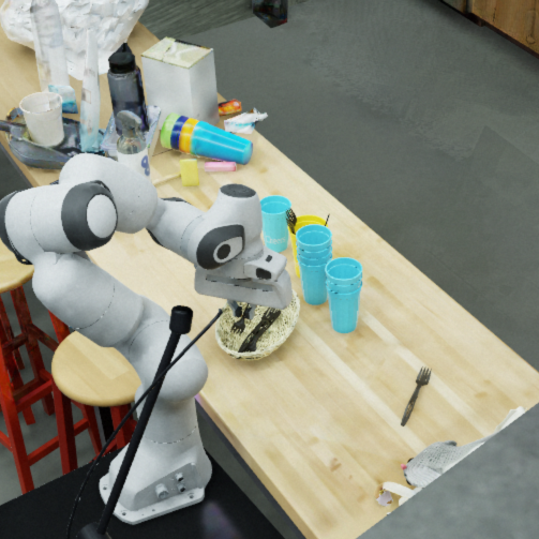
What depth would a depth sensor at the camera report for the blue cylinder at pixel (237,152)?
2.86 m

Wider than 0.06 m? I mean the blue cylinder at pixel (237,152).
Yes

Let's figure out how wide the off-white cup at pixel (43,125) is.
0.10 m

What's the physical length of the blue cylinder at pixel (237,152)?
0.16 m

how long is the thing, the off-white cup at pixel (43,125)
0.14 m

